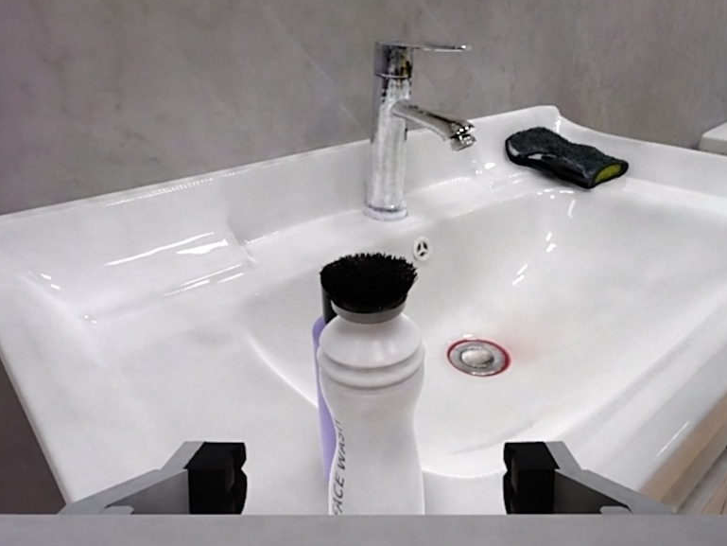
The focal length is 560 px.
How far is the tap at (x=389, y=53) away from the white bottle at (x=362, y=475)?
=> 45.1 centimeters
need distance the spot at (x=115, y=63) to the spot at (x=584, y=452)
=> 48.3 centimeters
So which is further, the spot at (x=441, y=463) or the tap at (x=389, y=53)?
=> the tap at (x=389, y=53)
What is the distance between the camera and the white bottle at (x=362, y=475)?
=> 22.2 centimeters
Pick the farther one: the spot at (x=115, y=63) or the spot at (x=689, y=61).
=> the spot at (x=689, y=61)
Could you work out the distance between the spot at (x=432, y=522) and the spot at (x=652, y=224)?
=> 68.0 centimeters
